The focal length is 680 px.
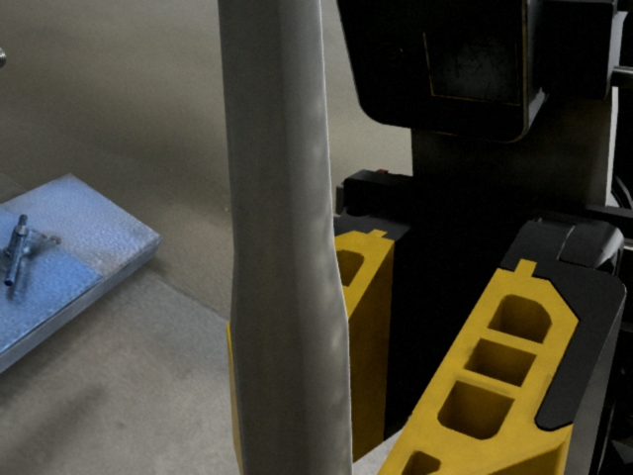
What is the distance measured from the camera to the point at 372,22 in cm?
14.4

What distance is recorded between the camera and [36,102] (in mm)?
648

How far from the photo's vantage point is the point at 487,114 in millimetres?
146

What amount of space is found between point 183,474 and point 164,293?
0.515 ft

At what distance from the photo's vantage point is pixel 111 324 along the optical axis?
0.475 metres

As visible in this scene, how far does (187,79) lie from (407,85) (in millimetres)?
752

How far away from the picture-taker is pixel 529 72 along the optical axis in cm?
13.5

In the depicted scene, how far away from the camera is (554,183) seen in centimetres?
17.3

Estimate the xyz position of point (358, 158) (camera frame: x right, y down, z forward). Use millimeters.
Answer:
(58, -108, 942)

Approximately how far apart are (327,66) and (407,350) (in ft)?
3.520

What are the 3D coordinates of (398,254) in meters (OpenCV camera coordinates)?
(0.019, 0.004, 0.160)

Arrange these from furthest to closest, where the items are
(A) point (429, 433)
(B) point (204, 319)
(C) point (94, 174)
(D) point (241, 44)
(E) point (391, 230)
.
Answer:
(C) point (94, 174)
(B) point (204, 319)
(E) point (391, 230)
(A) point (429, 433)
(D) point (241, 44)

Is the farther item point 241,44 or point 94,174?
point 94,174

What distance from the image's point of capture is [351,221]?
168 millimetres

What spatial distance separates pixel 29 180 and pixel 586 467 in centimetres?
50.9

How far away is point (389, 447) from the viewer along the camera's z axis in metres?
0.512

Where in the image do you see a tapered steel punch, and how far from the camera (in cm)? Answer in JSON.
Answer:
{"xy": [271, 36], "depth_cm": 8.1}
